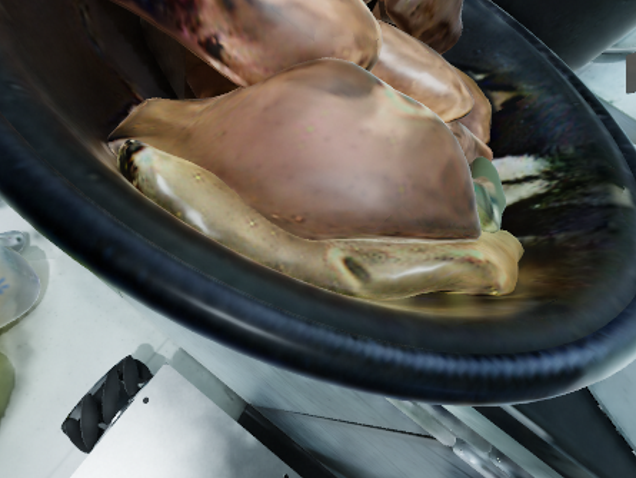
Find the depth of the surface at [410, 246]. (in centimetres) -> 10
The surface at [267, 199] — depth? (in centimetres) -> 8
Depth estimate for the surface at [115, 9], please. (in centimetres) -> 12
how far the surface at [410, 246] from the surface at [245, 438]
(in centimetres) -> 53
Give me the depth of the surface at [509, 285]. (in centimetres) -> 10
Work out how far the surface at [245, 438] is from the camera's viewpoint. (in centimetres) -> 48
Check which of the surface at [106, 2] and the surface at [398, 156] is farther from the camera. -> surface at [106, 2]
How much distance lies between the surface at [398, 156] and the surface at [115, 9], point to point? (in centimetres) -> 16
